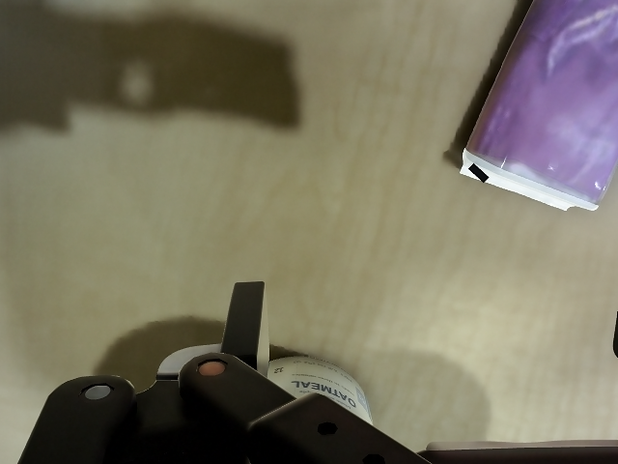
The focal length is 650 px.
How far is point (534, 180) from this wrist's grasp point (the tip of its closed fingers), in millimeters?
120

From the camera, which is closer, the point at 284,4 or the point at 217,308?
the point at 284,4

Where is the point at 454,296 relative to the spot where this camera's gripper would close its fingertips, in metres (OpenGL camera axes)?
(0.038, -0.015, -0.142)

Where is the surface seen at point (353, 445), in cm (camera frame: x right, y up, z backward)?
(0.6, -2.8, -8.6)

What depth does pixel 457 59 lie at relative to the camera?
274 millimetres

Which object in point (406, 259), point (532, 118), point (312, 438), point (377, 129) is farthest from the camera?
point (406, 259)

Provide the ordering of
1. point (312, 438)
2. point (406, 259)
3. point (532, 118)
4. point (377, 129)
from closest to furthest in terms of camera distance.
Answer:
1. point (312, 438)
2. point (532, 118)
3. point (377, 129)
4. point (406, 259)

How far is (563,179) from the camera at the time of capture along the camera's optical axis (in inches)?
10.51

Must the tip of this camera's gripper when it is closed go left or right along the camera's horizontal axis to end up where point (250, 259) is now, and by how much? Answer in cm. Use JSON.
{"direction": "left", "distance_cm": 6.1}

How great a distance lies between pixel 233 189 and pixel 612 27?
17.0cm

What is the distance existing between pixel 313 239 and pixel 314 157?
0.040 metres

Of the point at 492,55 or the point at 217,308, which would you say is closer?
the point at 492,55

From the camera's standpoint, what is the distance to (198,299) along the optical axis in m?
0.317

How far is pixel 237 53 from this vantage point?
0.903 ft

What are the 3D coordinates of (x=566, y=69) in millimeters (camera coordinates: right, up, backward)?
(102, 64, -255)

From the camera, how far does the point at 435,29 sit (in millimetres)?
270

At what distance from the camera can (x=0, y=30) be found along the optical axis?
0.274 metres

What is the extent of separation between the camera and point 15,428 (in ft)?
1.138

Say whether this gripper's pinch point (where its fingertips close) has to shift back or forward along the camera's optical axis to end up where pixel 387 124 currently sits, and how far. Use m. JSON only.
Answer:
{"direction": "forward", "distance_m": 0.113}

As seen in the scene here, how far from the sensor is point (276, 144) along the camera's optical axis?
0.947ft

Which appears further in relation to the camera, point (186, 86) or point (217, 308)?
point (217, 308)

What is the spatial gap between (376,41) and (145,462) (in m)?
0.210

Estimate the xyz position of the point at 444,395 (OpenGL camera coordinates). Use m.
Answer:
(0.070, -0.084, -0.333)

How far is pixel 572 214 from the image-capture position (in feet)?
0.974

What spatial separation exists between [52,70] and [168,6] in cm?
5.8

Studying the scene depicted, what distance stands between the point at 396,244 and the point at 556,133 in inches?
3.37

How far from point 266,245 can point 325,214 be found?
0.032 metres
